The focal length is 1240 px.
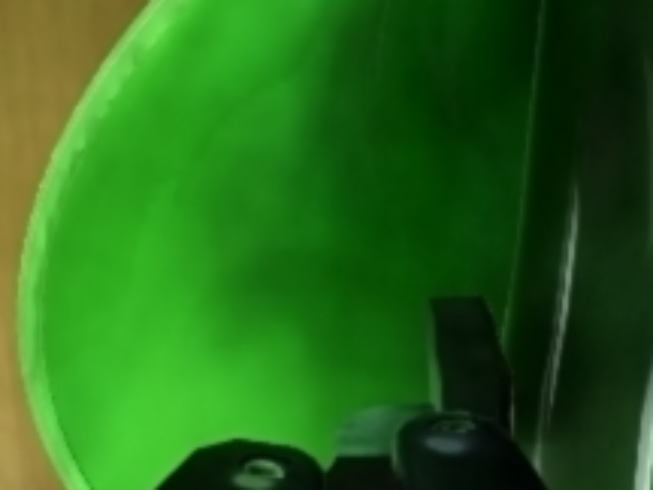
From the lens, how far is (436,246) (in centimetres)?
19.5

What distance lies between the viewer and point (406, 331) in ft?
0.628

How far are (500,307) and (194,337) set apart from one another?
0.060m

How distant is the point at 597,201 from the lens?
0.153 metres

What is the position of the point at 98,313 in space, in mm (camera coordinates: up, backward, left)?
(-7, -136, 25)

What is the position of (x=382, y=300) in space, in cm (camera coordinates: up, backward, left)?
(-0.9, -18.9, -0.9)

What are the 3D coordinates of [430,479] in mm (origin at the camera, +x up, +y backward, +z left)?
(-21, -111, -9)

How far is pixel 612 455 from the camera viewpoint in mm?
161

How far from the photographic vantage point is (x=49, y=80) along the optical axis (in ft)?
0.607

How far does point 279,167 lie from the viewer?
0.169 m

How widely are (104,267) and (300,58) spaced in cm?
4.4

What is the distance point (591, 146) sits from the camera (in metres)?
0.152

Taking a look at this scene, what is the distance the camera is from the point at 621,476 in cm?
16.2

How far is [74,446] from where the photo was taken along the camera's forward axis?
13.5cm
